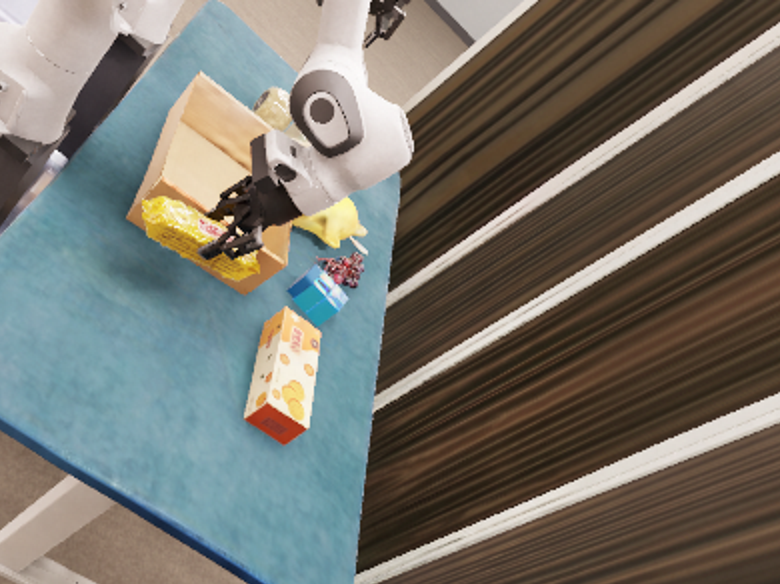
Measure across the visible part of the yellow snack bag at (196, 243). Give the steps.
Physical size ≈ 6.6 cm
Opposite edges: (188, 257), (210, 220)
Apparent size = √((210 − 188)² + (257 − 220)²) = 43 px
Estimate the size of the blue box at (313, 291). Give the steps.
Physical size ≈ 9.6 cm
Opposite edges: (300, 278), (335, 313)
Apparent size = √((335 − 300)² + (313 − 278)²) = 49 px
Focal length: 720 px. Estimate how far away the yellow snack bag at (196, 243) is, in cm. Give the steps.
Depth = focal length × physical size / apparent size = 720 × 6.6 / 43 = 110.5 cm
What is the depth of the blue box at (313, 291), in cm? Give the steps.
Depth = focal length × physical size / apparent size = 720 × 9.6 / 49 = 141.1 cm
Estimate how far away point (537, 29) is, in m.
2.001
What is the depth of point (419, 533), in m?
1.620
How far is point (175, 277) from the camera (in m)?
1.200
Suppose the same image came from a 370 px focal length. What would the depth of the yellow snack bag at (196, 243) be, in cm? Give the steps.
Depth = focal length × physical size / apparent size = 370 × 6.6 / 43 = 56.8 cm
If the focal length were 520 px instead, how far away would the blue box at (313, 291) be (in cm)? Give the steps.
Depth = focal length × physical size / apparent size = 520 × 9.6 / 49 = 101.9 cm
